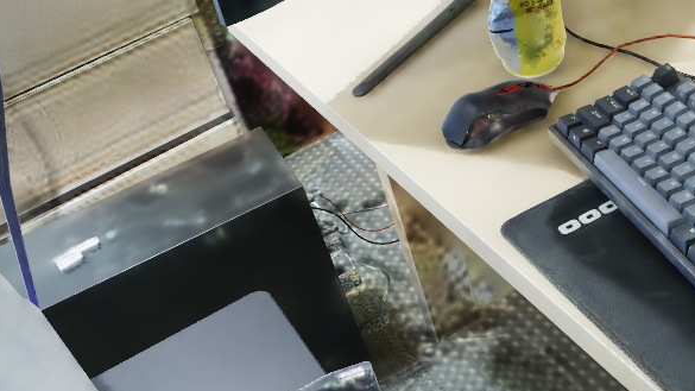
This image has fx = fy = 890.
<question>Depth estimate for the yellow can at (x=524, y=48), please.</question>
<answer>91.1 cm</answer>
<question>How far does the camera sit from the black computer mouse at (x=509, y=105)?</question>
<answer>85.9 cm</answer>
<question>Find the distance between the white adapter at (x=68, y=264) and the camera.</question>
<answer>146.3 cm</answer>
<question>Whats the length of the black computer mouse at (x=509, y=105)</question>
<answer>12.2 cm</answer>
